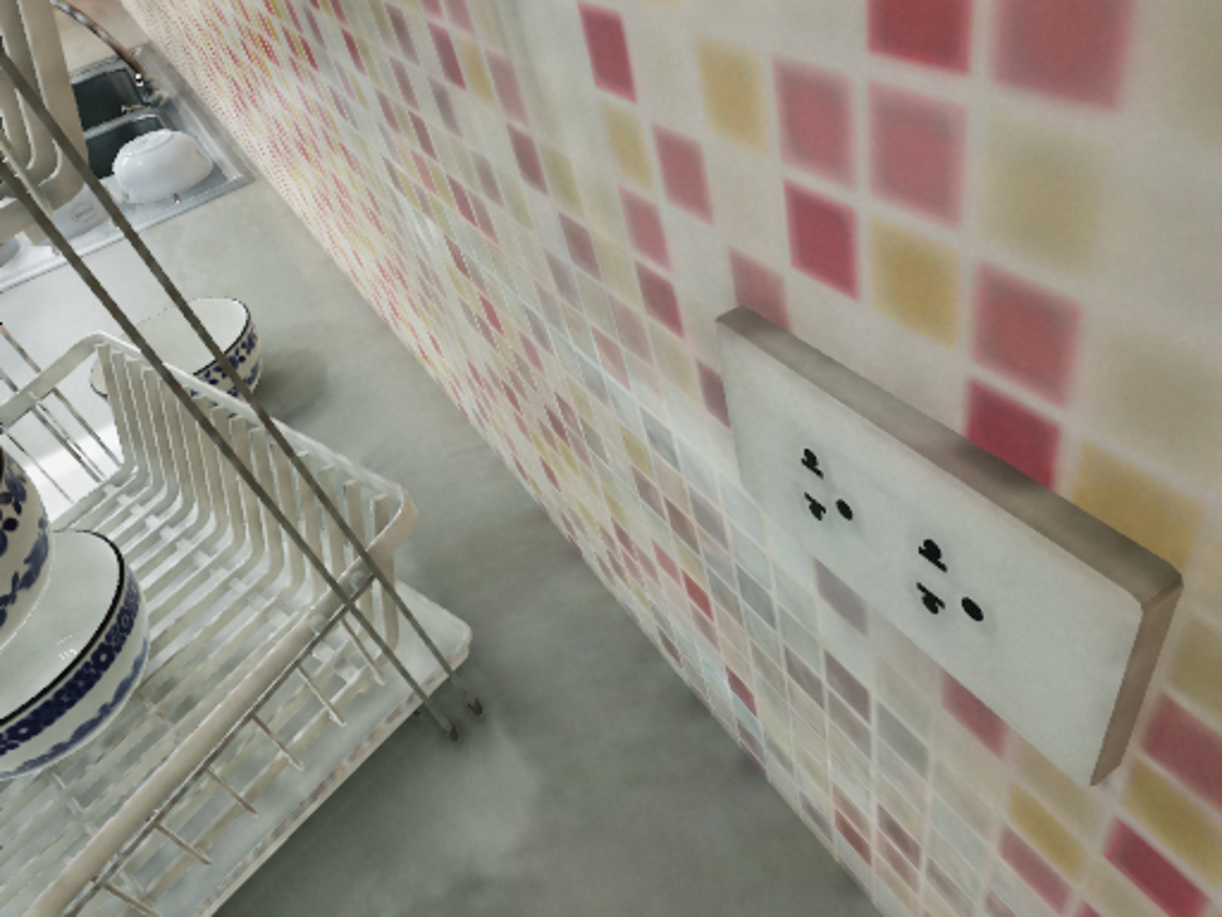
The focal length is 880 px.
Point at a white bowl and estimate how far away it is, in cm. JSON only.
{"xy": [156, 177], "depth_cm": 130.0}
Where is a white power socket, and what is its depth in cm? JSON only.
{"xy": [903, 488], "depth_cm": 18.5}
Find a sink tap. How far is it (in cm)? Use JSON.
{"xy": [151, 94], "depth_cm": 167.2}
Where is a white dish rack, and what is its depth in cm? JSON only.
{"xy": [163, 442], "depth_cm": 63.7}
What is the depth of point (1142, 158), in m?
0.113
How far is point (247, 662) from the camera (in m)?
0.521
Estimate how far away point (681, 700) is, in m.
0.506
